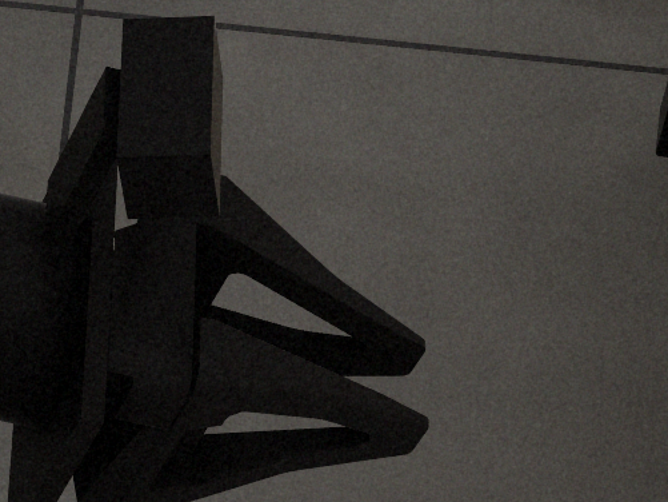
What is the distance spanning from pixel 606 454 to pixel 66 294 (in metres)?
0.968

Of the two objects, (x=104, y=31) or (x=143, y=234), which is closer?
(x=143, y=234)

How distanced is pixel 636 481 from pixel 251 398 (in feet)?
3.119

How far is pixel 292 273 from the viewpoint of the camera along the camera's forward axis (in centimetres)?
93.0

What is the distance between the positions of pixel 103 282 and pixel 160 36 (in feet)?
0.235

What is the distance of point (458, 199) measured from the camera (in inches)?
75.77

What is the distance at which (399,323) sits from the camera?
95.1cm

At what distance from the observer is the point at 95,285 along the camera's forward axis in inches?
35.12

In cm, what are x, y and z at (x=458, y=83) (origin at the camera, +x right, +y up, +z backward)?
(6.8, 9.2, -197.3)

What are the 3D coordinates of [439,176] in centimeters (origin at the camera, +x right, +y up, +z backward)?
(5.7, 4.0, -193.3)

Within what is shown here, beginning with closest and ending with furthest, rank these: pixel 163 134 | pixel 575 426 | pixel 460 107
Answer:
pixel 163 134, pixel 575 426, pixel 460 107

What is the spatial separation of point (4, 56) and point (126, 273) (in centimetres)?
106.3

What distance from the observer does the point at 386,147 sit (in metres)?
1.941

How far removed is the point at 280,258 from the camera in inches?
36.57

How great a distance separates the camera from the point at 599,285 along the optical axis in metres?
1.900

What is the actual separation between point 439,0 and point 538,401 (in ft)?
0.893

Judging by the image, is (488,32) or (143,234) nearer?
(143,234)

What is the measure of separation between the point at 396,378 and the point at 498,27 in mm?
250

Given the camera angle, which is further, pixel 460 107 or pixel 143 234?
pixel 460 107

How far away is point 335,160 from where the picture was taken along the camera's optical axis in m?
1.932

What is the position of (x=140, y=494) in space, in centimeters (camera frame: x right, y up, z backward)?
(-5.0, -6.3, -92.4)

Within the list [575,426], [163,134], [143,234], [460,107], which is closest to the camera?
[163,134]

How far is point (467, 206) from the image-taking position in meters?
1.923
